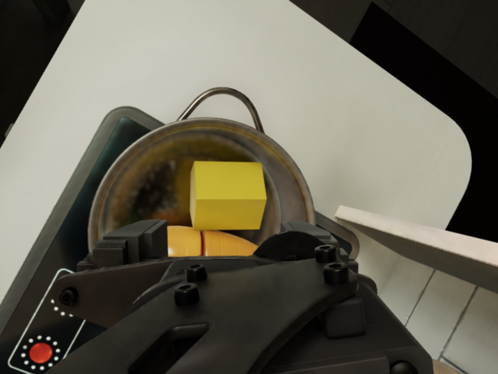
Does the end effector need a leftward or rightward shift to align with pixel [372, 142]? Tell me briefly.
Pretty sure it's right.
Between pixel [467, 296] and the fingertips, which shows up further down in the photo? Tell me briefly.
In the photo, pixel [467, 296] appears further down.
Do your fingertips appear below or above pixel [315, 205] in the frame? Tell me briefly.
In the frame, the fingertips are below pixel [315, 205].
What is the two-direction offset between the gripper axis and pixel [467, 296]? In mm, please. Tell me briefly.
You'd go 141 millimeters to the right and 45 millimeters down.
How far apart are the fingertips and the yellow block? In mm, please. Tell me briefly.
The yellow block is 51 millimeters away.
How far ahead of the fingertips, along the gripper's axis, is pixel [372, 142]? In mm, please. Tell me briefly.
122 millimeters.
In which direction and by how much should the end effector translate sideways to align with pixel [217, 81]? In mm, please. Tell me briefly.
Roughly 8 millimeters to the left for pixel [217, 81].
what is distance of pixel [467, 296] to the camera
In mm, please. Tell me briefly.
Somewhere near 264 millimeters.
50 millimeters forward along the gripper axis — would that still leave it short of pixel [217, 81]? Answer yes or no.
Yes.
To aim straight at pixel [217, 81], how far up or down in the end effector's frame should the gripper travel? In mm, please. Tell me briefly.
About 84 millimeters up.
